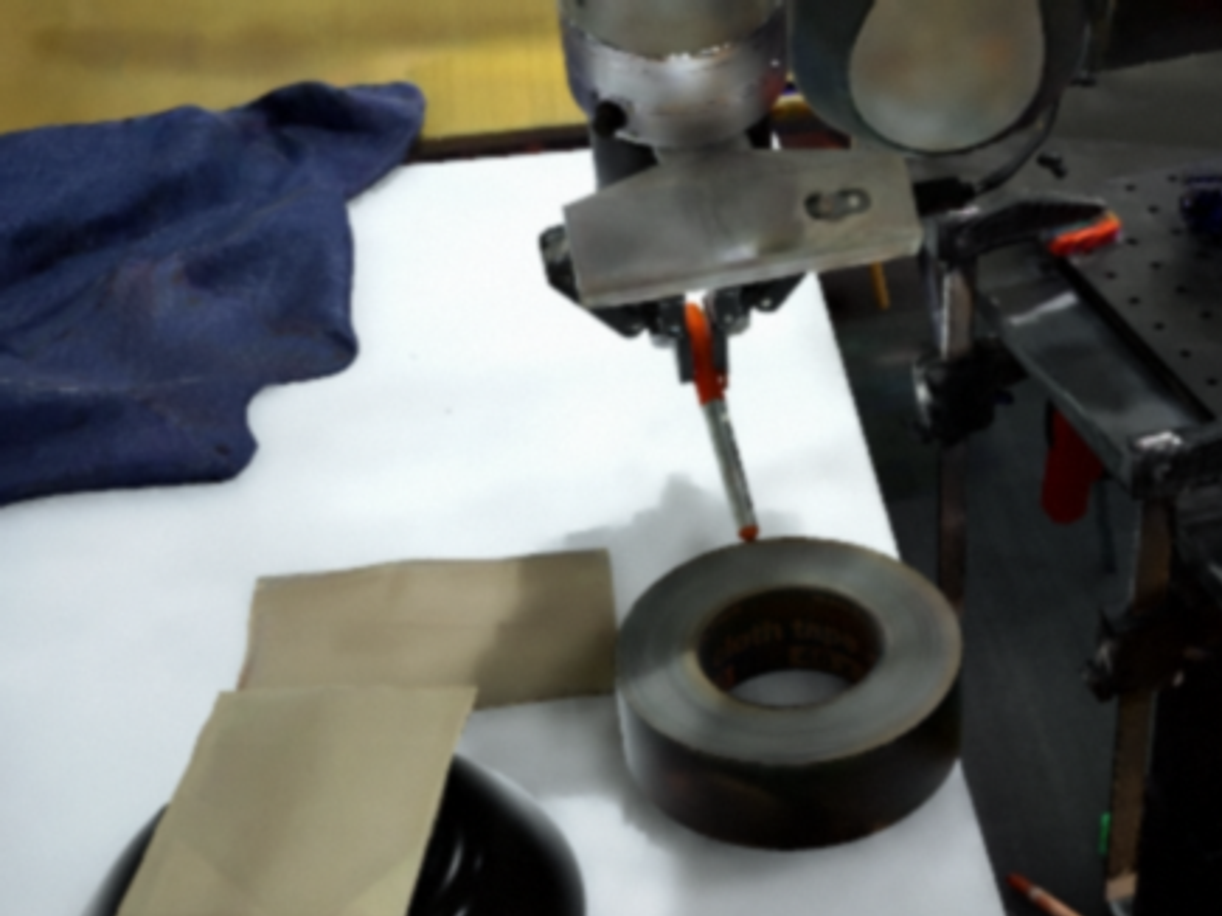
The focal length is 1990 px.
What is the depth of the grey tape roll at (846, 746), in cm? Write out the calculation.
Actual size ≈ 14.2 cm
Edge pixels: (618, 694), (963, 694)
Apparent size = 963 - 618 = 345 px
Distance = focal length × actual size / apparent size = 1990 × 14.2 / 345 = 81.9 cm
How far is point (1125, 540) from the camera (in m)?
2.129
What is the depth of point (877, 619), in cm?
84.7
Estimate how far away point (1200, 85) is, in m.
1.171
